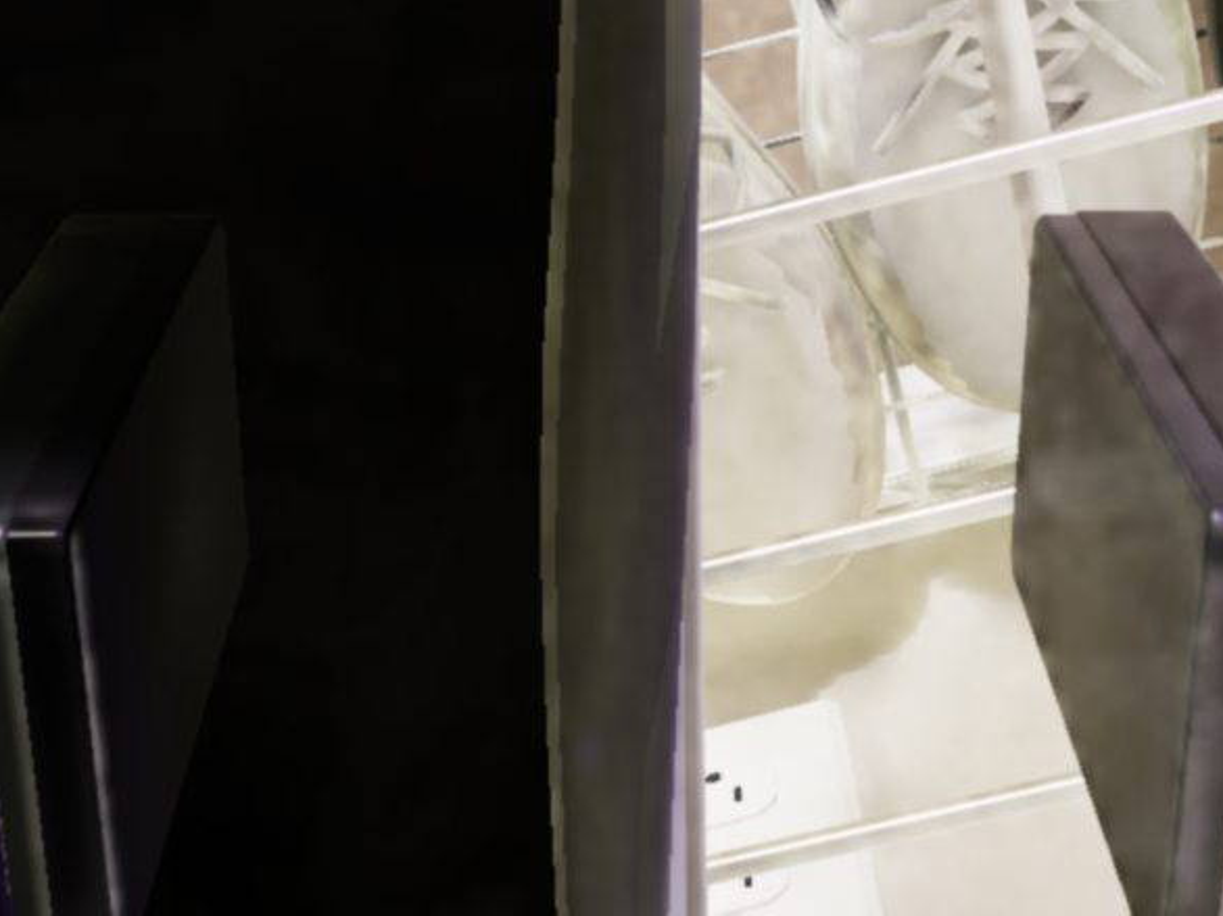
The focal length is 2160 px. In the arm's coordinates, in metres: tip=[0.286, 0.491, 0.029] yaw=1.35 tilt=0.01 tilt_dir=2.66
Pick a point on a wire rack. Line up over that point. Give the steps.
Wire rack: pixel (1029, 157)
Going straight down, the gripper lands at: (619, 318)
Gap right in the image: about 0.035 m
Gap up in the image: about -0.004 m
Image right, in the arm's axes = (cos(yaw), sin(yaw)) = (cos(1.35), sin(1.35)) = (0.219, 0.976)
Image up, in the arm's axes = (-sin(yaw), cos(yaw)) = (-0.976, 0.219)
Move = gap right * image right + gap up * image up = 0.035 * (0.219, 0.976) + (-0.004) * (-0.976, 0.219) = (0.012, 0.033) m
Target = tip + move = (0.286, 0.491) + (0.012, 0.033) = (0.298, 0.524) m
Distance to move = sqrt(0.012^2 + 0.033^2) = 0.035 m
Already lined up (within 0.02 m)? 0.035 >= 0.02, so no
